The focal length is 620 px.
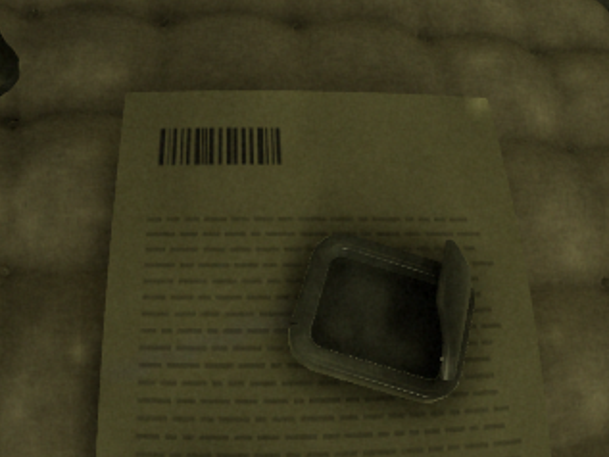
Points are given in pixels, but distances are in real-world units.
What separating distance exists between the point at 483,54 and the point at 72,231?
20.2cm

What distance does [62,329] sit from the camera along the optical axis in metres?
0.186

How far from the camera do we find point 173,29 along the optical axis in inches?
10.31

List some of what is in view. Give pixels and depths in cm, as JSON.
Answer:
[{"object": "small square tray", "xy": [387, 292], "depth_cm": 18.7}]

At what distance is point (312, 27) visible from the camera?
28.3 centimetres

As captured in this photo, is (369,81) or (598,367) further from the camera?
(369,81)

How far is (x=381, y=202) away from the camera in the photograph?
0.203 m

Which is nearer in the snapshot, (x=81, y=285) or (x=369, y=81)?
(x=81, y=285)

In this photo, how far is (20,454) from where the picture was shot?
0.172 metres

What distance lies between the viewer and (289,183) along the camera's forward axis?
0.665 feet

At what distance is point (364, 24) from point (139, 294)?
0.169m

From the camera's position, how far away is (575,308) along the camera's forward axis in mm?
239

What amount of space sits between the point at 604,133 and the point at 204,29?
201mm

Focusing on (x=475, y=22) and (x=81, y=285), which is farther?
(x=475, y=22)

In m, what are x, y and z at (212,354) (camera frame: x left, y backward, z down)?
(0.026, -0.176, 0.037)

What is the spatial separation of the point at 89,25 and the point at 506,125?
0.623 ft

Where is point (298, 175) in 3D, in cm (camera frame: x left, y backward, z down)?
(0.2, -20.4, -1.7)

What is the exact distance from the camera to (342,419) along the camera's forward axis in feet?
0.562
